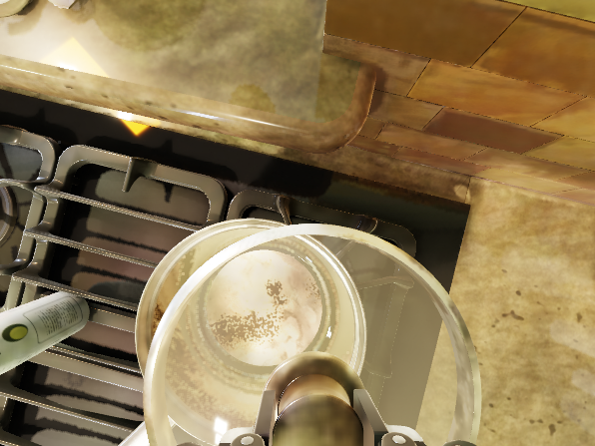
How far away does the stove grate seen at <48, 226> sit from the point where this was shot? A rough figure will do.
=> Looks like 35 cm.
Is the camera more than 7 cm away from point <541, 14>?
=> yes
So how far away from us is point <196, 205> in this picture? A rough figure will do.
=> Roughly 38 cm.
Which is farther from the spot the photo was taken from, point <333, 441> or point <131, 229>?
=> Point <131, 229>, by depth.
